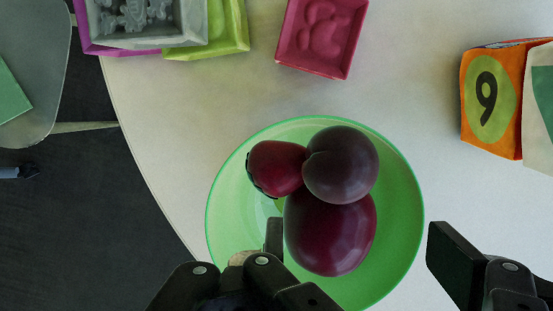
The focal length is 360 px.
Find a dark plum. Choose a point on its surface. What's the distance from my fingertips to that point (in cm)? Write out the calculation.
Where the fingertips would meet: at (354, 238), depth ≈ 16.6 cm
Dark plum: at (338, 152), depth ≈ 22.6 cm
Forward = object depth - fingertip depth = 22.6 - 16.6 = 6.0 cm
Right of the fingertips ≈ 0.3 cm
Down from the fingertips ≈ -4.0 cm
Straight-line distance = √(forward² + right² + down²) = √(6.0² + 0.3² + (-4.0)²) = 7.2 cm
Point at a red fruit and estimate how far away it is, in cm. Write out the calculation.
Pixel: (279, 158)
Opposite edges: (272, 199), (277, 140)
Size in pixels = √((277 - 272)² + (199 - 140)²) = 59 px
True size ≈ 4.5 cm
Depth = focal length · true size / size in pixels = 360 · 4.5 / 59 = 27.5 cm
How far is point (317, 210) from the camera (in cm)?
26.3
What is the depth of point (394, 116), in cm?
31.8
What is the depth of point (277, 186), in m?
0.264
